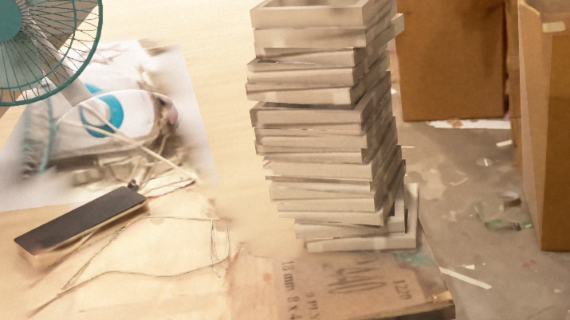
Question: I'm trying to tell which is farther from the camera, the spot at pixel <551, 230> or the spot at pixel <406, 230>. Return JSON.
Answer: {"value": "spot at pixel <551, 230>"}

Question: please estimate depth for the black rectangular slab at pixel <84, 232>
Measure in metres. Round it. Return JSON.
Answer: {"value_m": 0.8}

Question: Give me the direct distance from the spot at pixel <551, 230> to the spot at pixel <406, 230>. Measure in metres. Round it. Return JSON.
Answer: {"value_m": 1.5}

Question: Now find how far the spot at pixel <545, 98> is from the black rectangular slab at pixel <84, 232>. Measure in metres. Round it. Return JSON.
Answer: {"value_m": 1.5}

Question: In terms of distance to the camera, which is greater: the spot at pixel <545, 98> or the spot at pixel <365, 42>? Return JSON.
Answer: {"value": "spot at pixel <545, 98>"}

